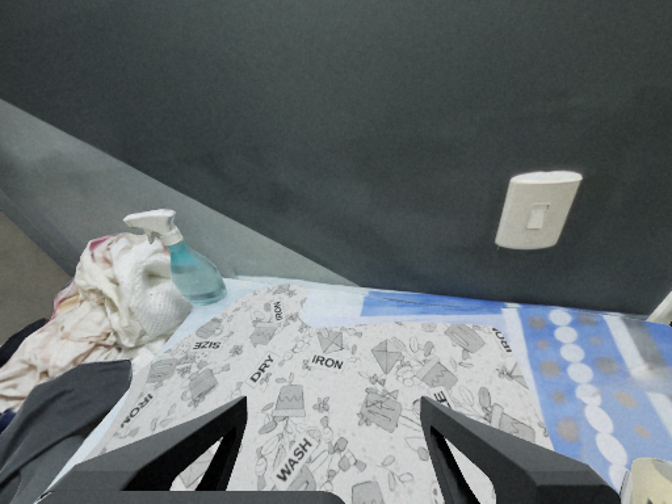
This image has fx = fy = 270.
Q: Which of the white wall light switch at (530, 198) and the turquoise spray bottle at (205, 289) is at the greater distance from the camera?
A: the turquoise spray bottle
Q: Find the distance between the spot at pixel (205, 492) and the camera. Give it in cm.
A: 6.0 cm
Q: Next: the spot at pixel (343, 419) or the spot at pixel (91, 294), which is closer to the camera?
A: the spot at pixel (343, 419)
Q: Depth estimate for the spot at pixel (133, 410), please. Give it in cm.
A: 41.8 cm
